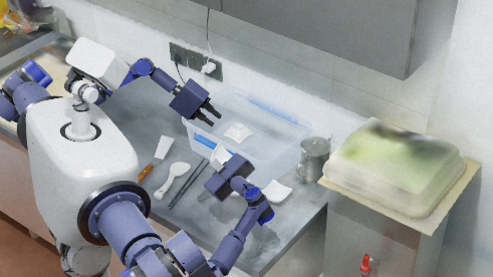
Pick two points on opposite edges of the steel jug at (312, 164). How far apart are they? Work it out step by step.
Real size ≈ 16.7 cm
Edges: (310, 182), (317, 136)
Size in pixels = √((317 − 310)² + (182 − 136)²) = 47 px
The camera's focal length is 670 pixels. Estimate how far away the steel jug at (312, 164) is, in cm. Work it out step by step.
Depth = focal length × real size ÷ size in pixels = 670 × 16.7 ÷ 47 = 238.1 cm
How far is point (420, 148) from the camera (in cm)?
201.4
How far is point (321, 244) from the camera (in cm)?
247.9
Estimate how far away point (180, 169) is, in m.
2.39
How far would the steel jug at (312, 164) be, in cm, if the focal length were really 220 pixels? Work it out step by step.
Depth = focal length × real size ÷ size in pixels = 220 × 16.7 ÷ 47 = 78.2 cm
